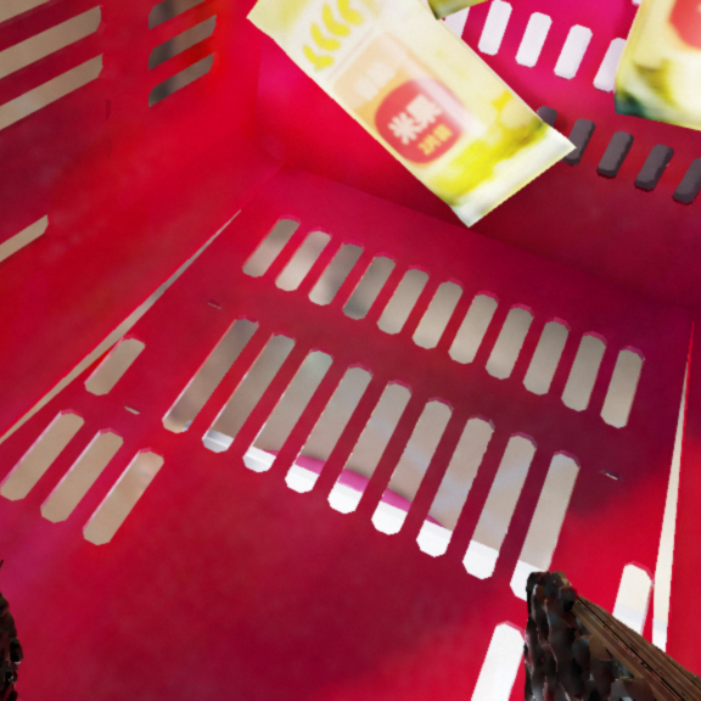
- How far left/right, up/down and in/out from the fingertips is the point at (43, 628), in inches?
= 2.0 to the left, then 2.8 down, then 2.8 forward
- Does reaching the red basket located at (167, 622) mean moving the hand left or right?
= left
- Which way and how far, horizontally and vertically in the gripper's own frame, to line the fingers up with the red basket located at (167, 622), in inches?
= 1.0 to the left, then 2.8 down
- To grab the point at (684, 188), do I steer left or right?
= right
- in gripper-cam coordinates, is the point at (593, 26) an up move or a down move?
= up
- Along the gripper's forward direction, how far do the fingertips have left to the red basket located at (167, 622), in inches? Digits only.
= 2.9
